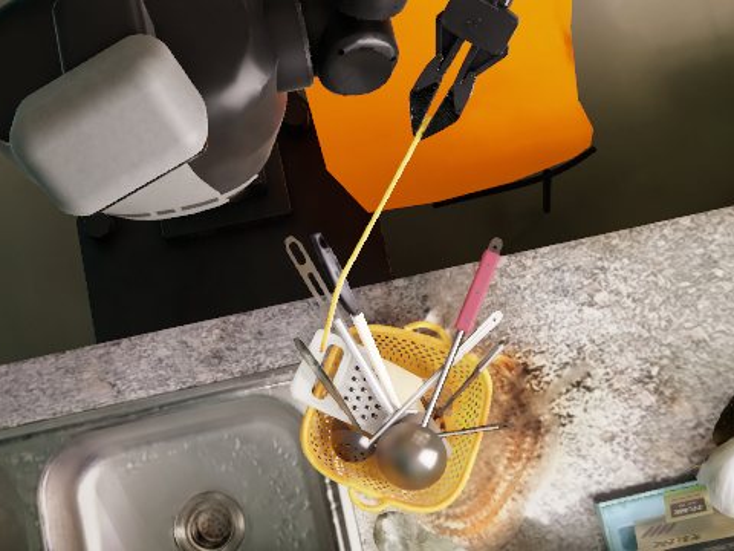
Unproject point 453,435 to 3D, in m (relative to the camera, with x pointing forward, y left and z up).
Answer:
(1.433, -0.115, -0.213)

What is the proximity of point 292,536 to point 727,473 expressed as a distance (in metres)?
0.644

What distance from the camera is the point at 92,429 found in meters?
1.507

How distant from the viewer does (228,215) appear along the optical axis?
2.065m

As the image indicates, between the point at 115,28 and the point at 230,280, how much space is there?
3.778ft

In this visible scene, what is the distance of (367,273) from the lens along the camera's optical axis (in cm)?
207.6

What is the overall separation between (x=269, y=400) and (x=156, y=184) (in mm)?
501

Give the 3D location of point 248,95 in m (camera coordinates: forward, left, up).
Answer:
(1.044, 0.115, 0.174)

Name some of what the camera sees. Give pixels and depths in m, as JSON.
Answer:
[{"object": "small silver slotted ladle", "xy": [361, 441], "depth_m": 1.430}, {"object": "pink handled steel ladle", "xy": [399, 449], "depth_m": 1.409}, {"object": "grater", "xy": [355, 378], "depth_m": 1.454}, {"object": "long silver metal utensil", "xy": [340, 323], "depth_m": 1.441}, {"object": "yellow basket", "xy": [405, 504], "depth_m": 1.408}, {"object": "long thin utensil", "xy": [309, 358], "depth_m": 1.419}]

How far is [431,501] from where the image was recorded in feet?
4.686

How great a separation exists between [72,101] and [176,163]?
10.0 cm

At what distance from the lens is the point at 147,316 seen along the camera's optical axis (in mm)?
2056

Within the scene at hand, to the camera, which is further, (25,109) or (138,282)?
(138,282)

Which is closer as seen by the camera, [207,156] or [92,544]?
[207,156]

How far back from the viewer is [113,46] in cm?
92.1

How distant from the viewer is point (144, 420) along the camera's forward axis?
151.8cm

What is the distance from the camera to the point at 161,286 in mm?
2067

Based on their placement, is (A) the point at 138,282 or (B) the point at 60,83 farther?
(A) the point at 138,282
